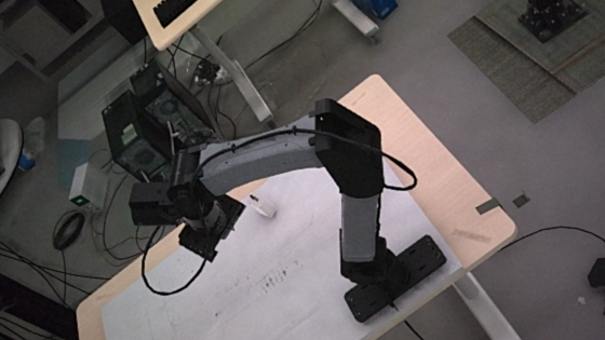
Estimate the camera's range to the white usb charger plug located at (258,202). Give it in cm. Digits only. 144
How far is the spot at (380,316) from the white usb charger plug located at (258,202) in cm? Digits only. 41
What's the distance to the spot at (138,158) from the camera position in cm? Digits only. 262
